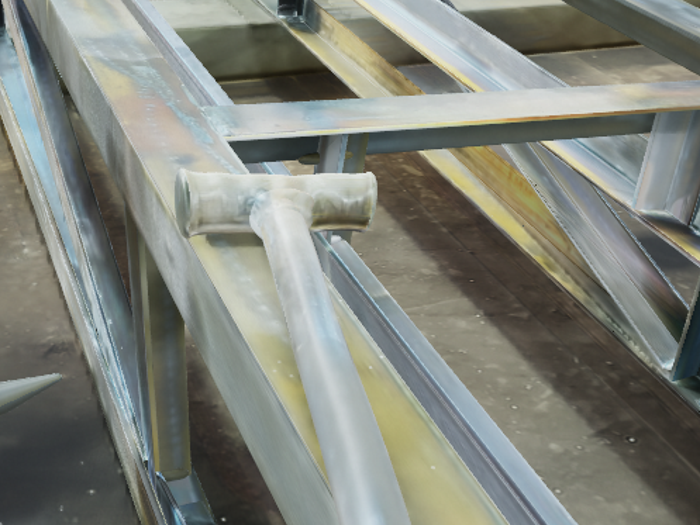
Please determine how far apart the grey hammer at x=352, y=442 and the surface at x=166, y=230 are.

0.212 metres

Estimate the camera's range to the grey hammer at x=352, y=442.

0.332 metres

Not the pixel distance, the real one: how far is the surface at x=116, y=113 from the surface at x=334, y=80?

1.212 metres

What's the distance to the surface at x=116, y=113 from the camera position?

0.584 metres

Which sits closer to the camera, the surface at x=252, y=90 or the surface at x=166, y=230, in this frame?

The surface at x=166, y=230

